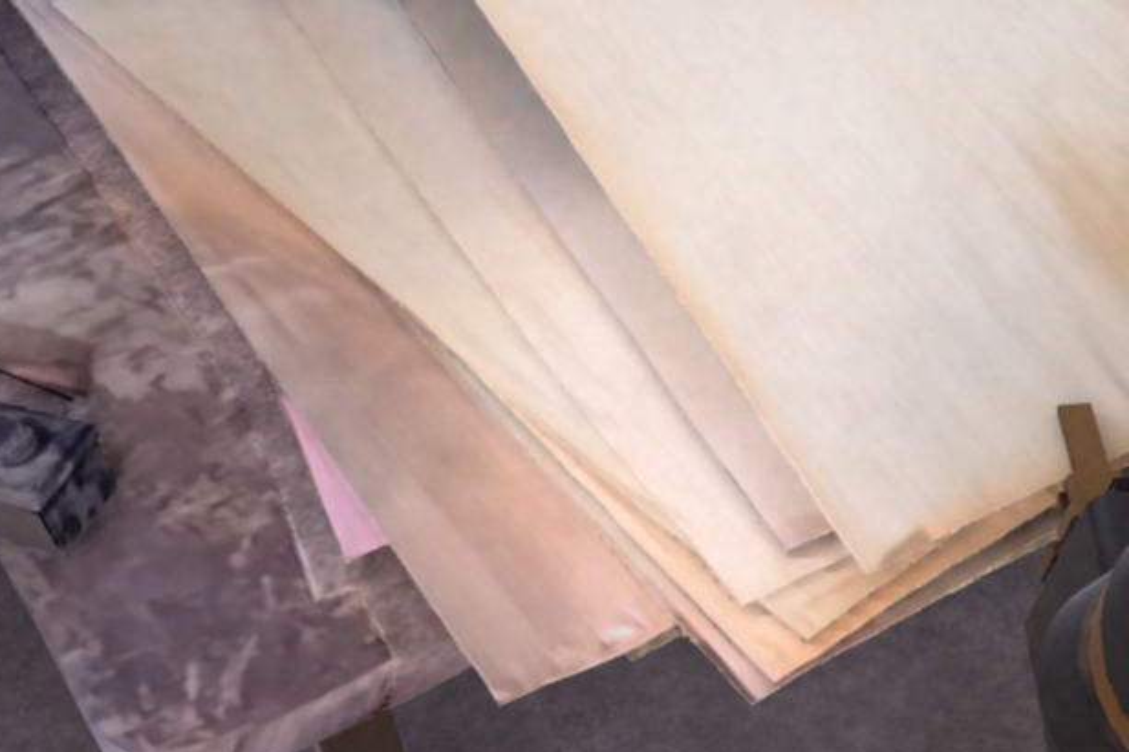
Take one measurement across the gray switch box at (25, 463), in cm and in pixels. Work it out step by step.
True span ≈ 8.5 cm
Edges: (3, 537), (41, 412)
Apparent span = √((41 − 3)² + (537 − 412)²) = 131 px
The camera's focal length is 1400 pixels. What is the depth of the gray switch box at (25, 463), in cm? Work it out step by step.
Distance = focal length × true span ÷ apparent span = 1400 × 8.5 ÷ 131 = 90.8 cm
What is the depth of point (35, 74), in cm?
136.3
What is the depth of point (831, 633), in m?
0.676
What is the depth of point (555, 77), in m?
0.800
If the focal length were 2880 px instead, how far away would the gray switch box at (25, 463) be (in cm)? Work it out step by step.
Distance = focal length × true span ÷ apparent span = 2880 × 8.5 ÷ 131 = 186.9 cm
